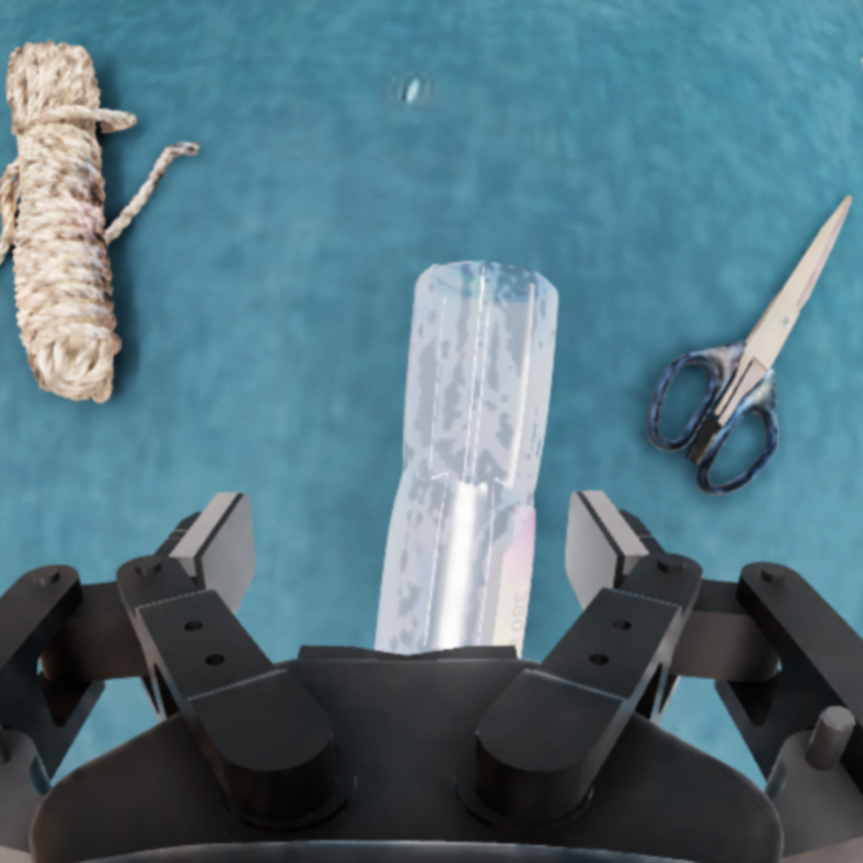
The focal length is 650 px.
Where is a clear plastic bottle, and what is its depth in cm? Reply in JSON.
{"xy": [444, 572], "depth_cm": 20.9}
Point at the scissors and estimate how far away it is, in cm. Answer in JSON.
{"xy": [761, 402], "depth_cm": 25.5}
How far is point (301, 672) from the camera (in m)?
0.082
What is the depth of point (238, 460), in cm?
26.6
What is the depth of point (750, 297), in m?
0.266
